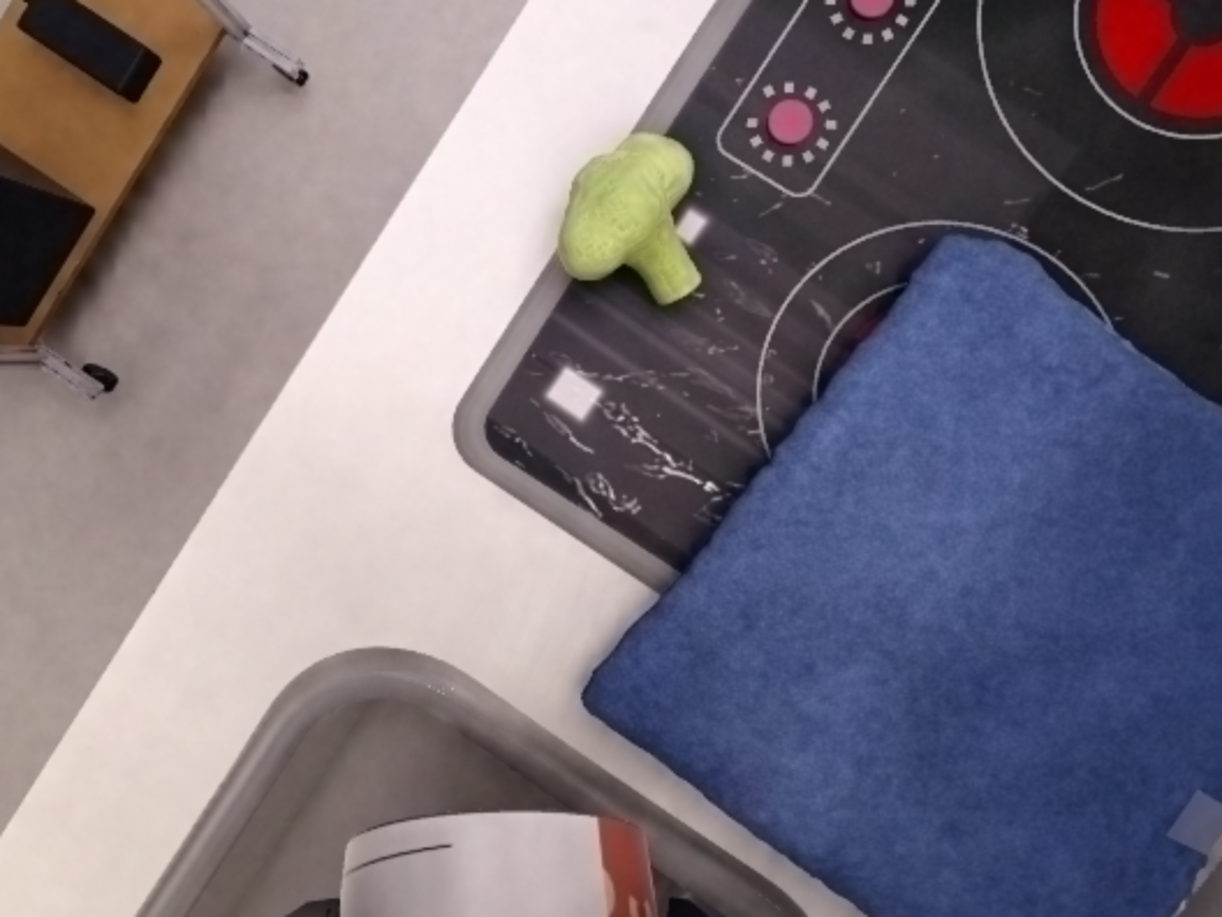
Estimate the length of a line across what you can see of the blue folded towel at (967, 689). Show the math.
True size ≈ 14.8 cm
Edges: (824, 883), (1191, 389)
Apparent size = sqrt((1191 - 824)^2 + (883 - 389)^2) = 615 px
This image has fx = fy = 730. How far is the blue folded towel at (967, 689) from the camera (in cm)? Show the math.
Depth = focal length * true size / apparent size = 730 * 14.8 / 615 = 17.6 cm
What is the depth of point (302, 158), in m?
0.891
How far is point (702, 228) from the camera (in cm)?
19.0
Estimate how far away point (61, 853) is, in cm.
21.2
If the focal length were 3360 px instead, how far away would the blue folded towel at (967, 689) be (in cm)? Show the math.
Depth = focal length * true size / apparent size = 3360 * 14.8 / 615 = 80.9 cm
